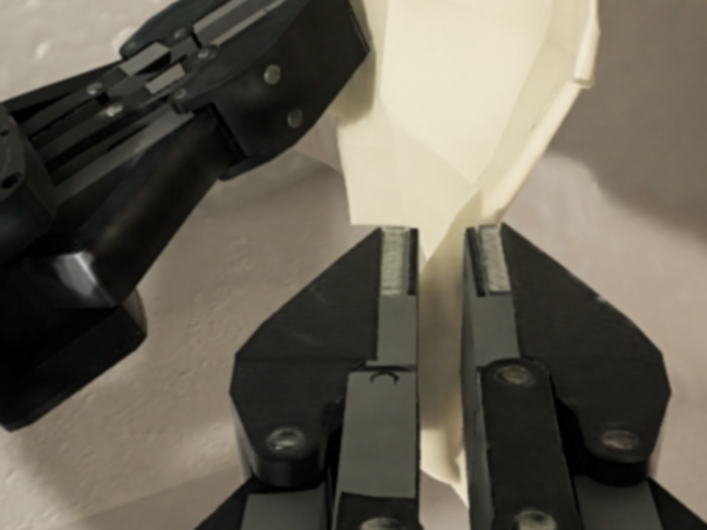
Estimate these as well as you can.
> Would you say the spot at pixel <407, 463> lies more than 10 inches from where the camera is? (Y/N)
N.
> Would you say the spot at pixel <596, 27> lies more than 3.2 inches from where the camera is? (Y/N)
Y.
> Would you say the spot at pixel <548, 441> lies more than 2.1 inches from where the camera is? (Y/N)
Y.
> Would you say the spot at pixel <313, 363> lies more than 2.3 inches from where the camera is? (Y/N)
Y.
